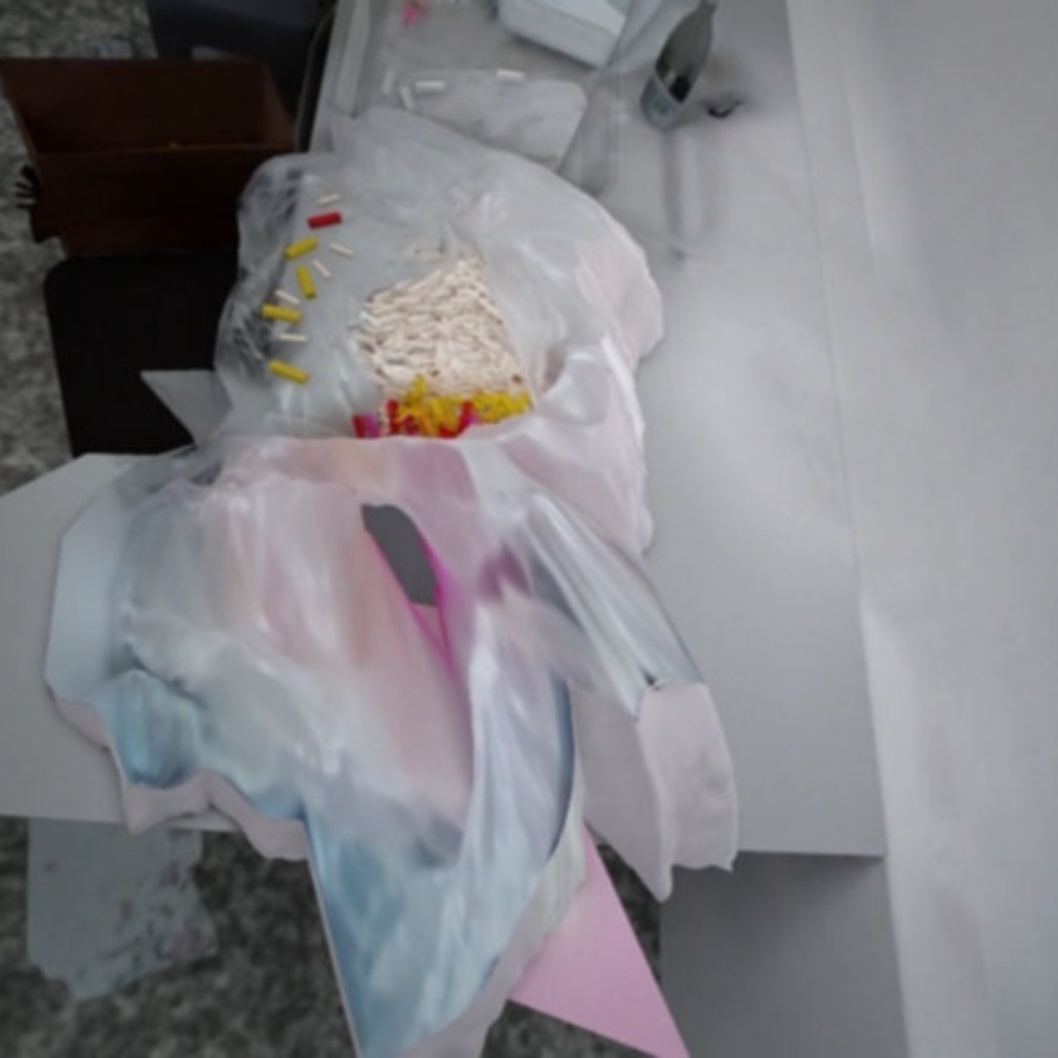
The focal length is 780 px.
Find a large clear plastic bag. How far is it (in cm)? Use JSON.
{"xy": [553, 281], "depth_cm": 91.8}
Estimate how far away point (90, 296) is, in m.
1.251
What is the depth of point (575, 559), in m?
0.747
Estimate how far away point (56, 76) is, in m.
1.278
